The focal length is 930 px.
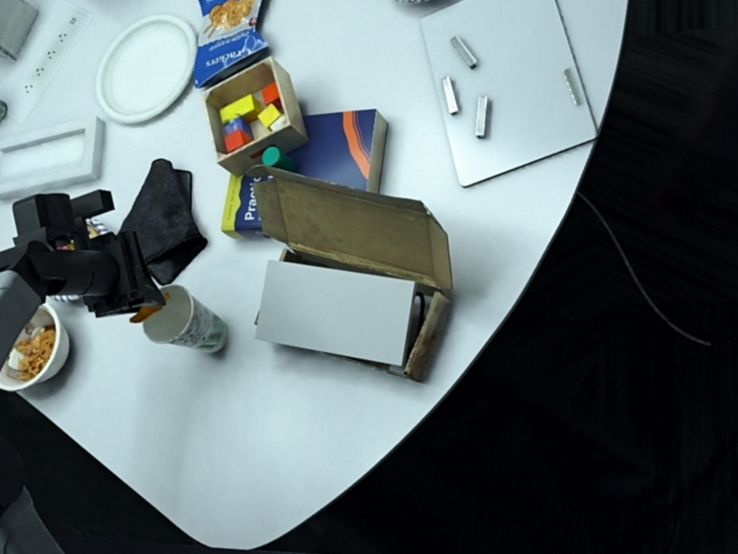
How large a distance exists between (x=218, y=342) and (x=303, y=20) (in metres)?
0.56

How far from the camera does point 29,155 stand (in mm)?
1701

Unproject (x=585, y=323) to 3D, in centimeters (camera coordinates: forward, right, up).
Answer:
(197.7, 46.3, -9.8)

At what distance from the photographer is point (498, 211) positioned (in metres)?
1.29

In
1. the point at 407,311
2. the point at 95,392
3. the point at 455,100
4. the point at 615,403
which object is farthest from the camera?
the point at 615,403

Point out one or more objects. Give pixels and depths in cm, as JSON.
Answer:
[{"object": "white board", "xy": [515, 9], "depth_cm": 137.0}, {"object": "white rectangular tray", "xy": [48, 170], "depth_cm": 166.8}, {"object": "white slab", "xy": [378, 331], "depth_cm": 123.6}, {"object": "white plate", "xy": [137, 91], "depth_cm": 164.9}, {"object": "blue snack bag", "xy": [228, 41], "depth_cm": 155.2}]

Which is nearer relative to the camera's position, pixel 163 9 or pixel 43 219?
pixel 43 219

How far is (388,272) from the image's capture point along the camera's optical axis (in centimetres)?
127.7

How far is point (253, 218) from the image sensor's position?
1.41 m

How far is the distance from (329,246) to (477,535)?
89.3 centimetres

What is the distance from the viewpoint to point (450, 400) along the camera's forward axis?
6.713ft

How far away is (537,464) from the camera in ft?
6.31

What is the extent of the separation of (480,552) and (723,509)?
48.8 cm

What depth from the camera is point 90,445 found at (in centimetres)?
145.2

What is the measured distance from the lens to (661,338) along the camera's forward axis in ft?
6.24

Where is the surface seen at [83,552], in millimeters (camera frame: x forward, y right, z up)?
(1283, -394, -381)

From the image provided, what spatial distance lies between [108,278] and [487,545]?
108.3 centimetres

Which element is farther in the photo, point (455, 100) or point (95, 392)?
point (95, 392)
